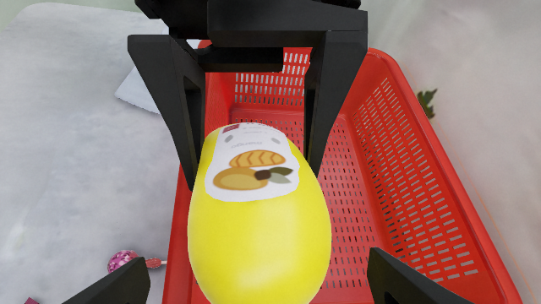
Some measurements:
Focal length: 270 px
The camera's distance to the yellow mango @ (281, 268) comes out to 88 millimetres.
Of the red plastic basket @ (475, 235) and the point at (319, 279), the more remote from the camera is the red plastic basket @ (475, 235).
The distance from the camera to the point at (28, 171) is 319 millimetres.
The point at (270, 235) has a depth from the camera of 92 millimetres.
